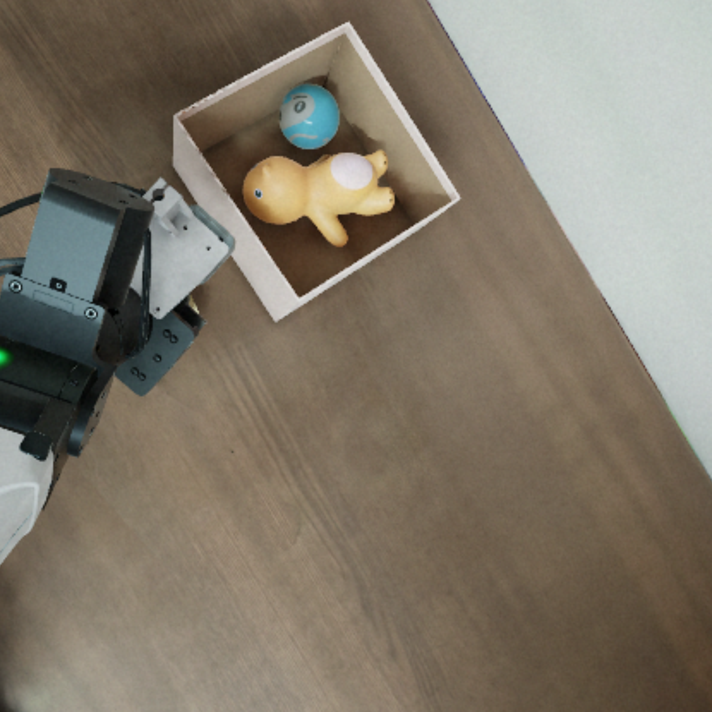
What is the distance between the camera and the yellow animal toy at x=331, y=182?
A) 62.1 cm
B) 30.5 cm
=> A
What is the distance between the camera and the blue ball at x=307, y=120?
A) 96.6 cm
B) 146.9 cm
C) 223.4 cm
D) 63.5 cm
=> D
What is the distance between the camera and the spot at pixel x=494, y=477?
A) 35.1 cm
B) 49.8 cm
C) 24.8 cm
D) 70.5 cm
=> D
What is the distance between the camera and the spot at pixel x=237, y=318?
A) 65.0 cm
B) 186.2 cm
C) 131.1 cm
D) 92.3 cm
=> A
What is the distance between the camera and the spot at pixel x=381, y=83?
A) 29.6 cm
B) 265.6 cm
C) 127.8 cm
D) 61.5 cm
=> D
What is the distance between the camera and the spot at pixel x=575, y=666?
A) 15.7 cm
B) 149.3 cm
C) 70.5 cm
D) 33.3 cm
=> C
The spot at pixel x=467, y=174 — depth?
A) 132.6 cm
B) 73.8 cm
=> B
